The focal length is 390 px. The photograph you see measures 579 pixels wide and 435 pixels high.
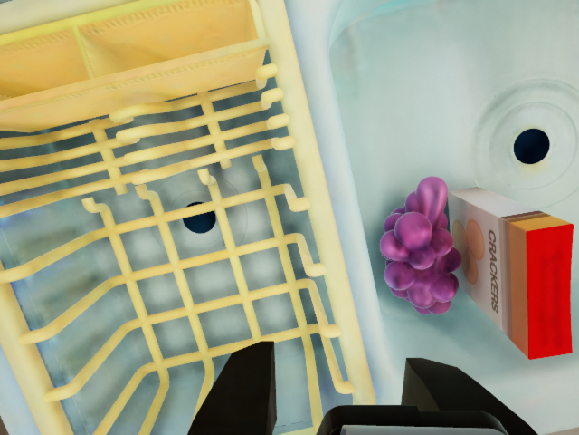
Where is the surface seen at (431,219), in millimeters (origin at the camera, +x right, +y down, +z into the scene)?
(62, 1, 168)

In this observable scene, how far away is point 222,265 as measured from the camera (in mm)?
201

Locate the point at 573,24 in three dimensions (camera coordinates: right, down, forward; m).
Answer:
(0.133, -0.090, 0.183)

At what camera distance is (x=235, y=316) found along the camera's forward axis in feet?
0.678

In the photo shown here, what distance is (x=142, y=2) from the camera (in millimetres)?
119

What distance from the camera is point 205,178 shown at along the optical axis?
171mm

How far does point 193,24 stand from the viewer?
134 millimetres

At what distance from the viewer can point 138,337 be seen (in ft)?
0.684

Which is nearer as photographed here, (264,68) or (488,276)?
(264,68)

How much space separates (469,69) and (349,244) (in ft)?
0.366

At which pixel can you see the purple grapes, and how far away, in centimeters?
(419, 248), 16.6 centimeters

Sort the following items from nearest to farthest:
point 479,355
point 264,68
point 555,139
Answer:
point 264,68 → point 479,355 → point 555,139

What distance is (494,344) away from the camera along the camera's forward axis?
17.8cm

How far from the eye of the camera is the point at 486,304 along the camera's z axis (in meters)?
0.170

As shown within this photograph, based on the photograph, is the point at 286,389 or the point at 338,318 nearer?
the point at 338,318

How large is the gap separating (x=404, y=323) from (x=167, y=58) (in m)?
0.170

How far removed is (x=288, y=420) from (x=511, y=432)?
4.16 inches

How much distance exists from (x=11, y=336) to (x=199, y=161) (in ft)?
0.313

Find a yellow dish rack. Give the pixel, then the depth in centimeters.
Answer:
[109, 56], 14.0 centimeters
